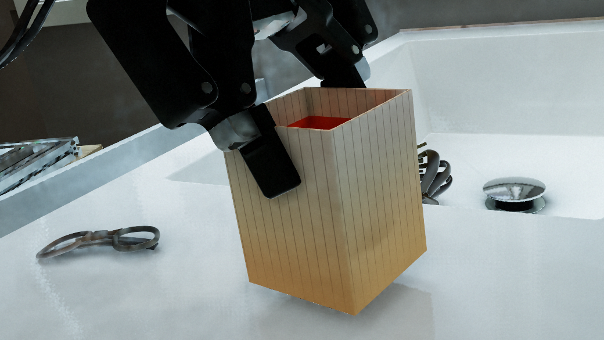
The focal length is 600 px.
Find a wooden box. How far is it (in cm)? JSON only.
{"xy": [345, 153], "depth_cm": 23.5}
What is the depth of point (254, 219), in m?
0.274
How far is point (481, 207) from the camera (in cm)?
64.5
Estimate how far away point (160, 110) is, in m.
0.233
